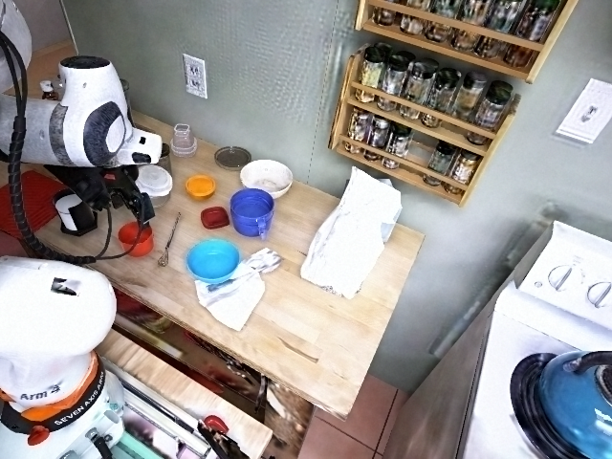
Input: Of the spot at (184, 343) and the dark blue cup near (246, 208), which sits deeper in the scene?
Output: The spot at (184, 343).
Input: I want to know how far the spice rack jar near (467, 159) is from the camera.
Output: 78.6 centimetres.
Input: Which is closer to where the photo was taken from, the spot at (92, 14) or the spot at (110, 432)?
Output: The spot at (110, 432).
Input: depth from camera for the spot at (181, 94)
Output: 116.7 centimetres.
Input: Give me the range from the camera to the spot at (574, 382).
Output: 69.9 centimetres.
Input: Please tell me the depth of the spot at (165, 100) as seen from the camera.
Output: 121.4 centimetres.
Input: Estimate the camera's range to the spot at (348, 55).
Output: 86.9 centimetres.
